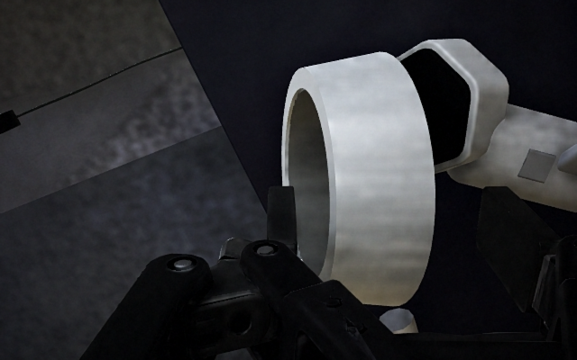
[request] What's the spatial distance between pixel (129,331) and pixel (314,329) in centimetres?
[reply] about 3.2 cm
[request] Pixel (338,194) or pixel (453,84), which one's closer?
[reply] pixel (338,194)
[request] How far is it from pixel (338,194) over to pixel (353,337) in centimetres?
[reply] about 7.0 cm
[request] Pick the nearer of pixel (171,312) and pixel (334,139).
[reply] pixel (171,312)
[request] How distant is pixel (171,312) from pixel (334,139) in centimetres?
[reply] about 7.5 cm
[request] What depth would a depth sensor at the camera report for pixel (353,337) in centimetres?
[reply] about 8.7 cm
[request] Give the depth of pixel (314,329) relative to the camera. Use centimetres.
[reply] about 9.2 cm
